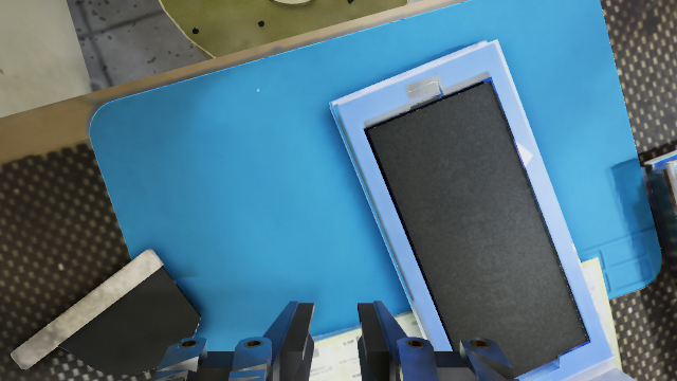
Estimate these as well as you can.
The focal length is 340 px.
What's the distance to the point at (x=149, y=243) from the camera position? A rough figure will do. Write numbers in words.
twenty-one centimetres
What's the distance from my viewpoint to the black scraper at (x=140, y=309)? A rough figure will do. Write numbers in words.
twenty centimetres
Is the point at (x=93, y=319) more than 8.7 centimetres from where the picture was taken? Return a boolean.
true
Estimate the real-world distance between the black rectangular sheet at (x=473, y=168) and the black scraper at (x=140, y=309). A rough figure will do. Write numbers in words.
twenty-one centimetres
